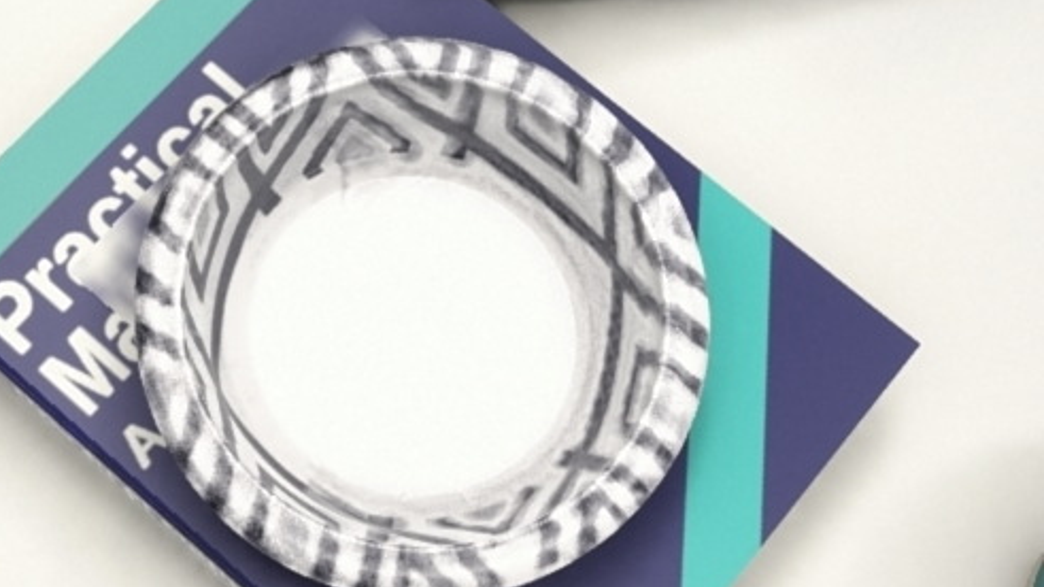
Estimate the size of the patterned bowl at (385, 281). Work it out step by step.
Actual size: about 15.2 cm
Edges: (292, 63), (547, 573)
Size in pixels = sqrt((547 - 292)^2 + (573 - 63)^2) = 570 px
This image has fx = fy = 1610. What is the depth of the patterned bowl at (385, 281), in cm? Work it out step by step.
Distance from the camera = focal length * actual size / size in pixels = 1610 * 15.2 / 570 = 42.9 cm
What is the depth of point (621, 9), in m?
0.54
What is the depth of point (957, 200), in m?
0.53
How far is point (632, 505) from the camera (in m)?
0.41
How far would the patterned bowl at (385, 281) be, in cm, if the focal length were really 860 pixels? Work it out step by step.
Distance from the camera = focal length * actual size / size in pixels = 860 * 15.2 / 570 = 22.9 cm
